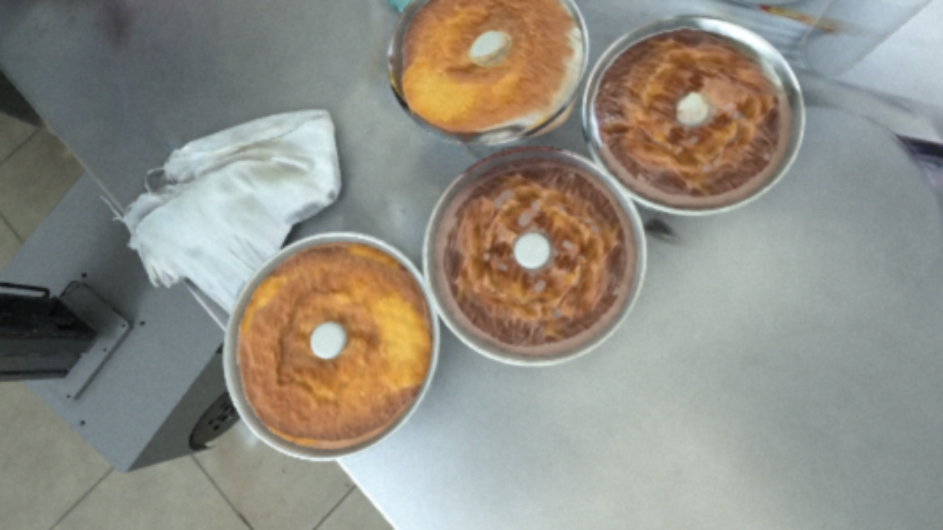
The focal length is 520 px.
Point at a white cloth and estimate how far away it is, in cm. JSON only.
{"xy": [235, 232], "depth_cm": 53.8}
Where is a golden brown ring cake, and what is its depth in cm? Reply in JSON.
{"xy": [435, 52], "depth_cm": 50.5}
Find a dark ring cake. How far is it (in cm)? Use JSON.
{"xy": [553, 195], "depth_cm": 46.0}
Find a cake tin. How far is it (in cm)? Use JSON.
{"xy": [447, 193], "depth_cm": 47.5}
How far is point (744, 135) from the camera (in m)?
0.46
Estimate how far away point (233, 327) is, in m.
0.47
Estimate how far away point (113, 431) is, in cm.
104.4
